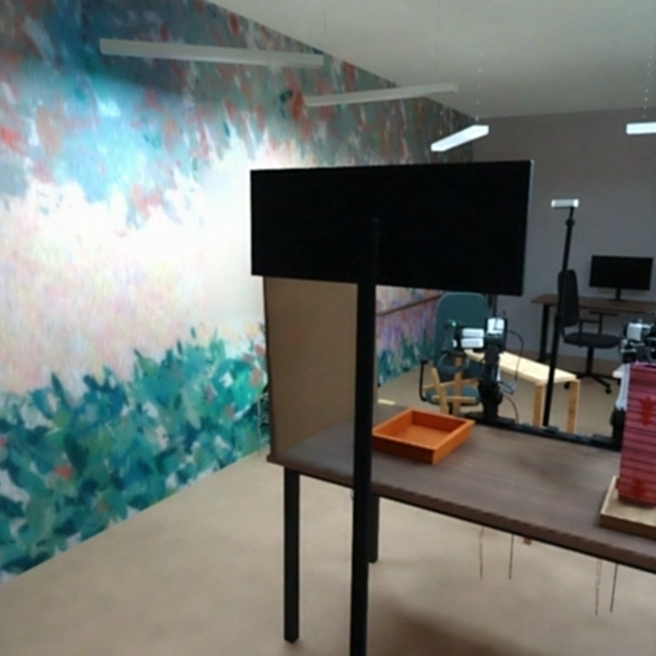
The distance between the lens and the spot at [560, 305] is 2.39 meters.
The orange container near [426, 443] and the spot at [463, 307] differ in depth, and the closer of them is the orange container near [426, 443].
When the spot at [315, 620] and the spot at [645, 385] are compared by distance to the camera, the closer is the spot at [645, 385].
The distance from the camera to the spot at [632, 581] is 2.81 meters.
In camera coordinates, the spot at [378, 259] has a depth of 1.78 meters.
